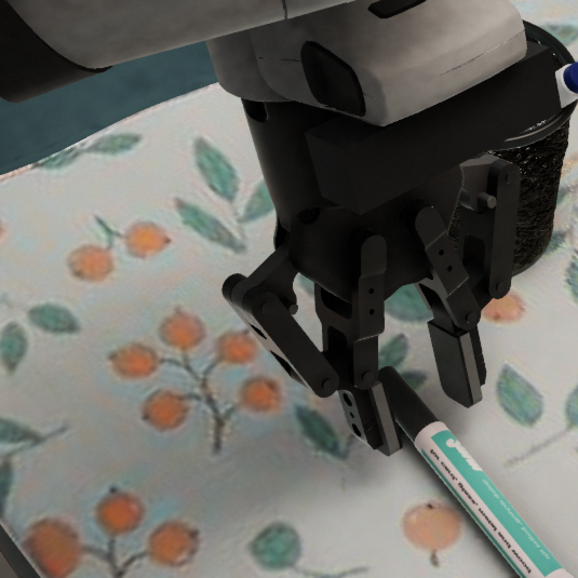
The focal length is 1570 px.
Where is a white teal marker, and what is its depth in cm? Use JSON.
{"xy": [454, 460], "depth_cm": 67.2}
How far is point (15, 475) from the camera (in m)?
0.678
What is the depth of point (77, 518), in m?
0.666
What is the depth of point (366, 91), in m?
0.516
